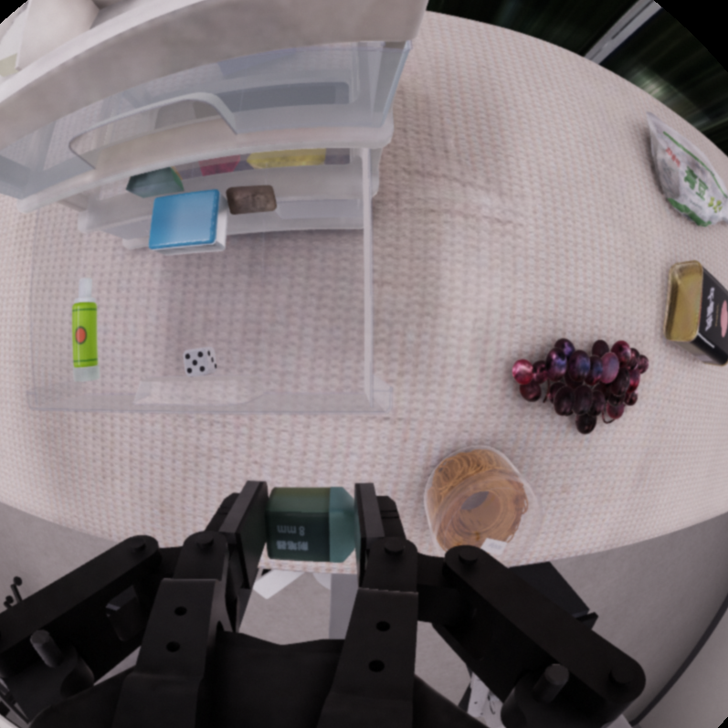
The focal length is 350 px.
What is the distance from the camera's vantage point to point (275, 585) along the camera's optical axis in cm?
82.4

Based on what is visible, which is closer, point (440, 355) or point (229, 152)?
point (229, 152)

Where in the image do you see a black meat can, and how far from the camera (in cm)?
[711,342], 23.6 cm

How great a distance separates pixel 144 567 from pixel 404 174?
0.295 meters

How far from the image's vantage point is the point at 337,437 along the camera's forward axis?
27.0 centimetres

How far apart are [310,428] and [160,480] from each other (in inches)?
5.91

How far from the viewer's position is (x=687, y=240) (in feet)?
0.920

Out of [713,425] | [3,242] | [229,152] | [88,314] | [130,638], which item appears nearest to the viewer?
[130,638]

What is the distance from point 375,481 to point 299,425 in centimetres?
7.9

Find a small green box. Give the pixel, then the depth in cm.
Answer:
(300, 523), 11.2 cm

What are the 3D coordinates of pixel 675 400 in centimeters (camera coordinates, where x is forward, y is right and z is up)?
(29.4, 37.1, -3.2)

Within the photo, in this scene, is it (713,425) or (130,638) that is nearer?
(130,638)

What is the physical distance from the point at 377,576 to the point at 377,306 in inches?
8.52

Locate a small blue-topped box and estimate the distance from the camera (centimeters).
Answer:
[178,214], 15.7 centimeters

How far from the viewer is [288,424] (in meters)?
0.266

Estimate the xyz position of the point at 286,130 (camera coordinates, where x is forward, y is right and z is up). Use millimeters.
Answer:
(122, -31, 100)

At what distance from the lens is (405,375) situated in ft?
0.884

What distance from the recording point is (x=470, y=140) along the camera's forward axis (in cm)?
25.7

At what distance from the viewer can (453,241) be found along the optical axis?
0.263 meters

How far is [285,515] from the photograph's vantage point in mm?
112
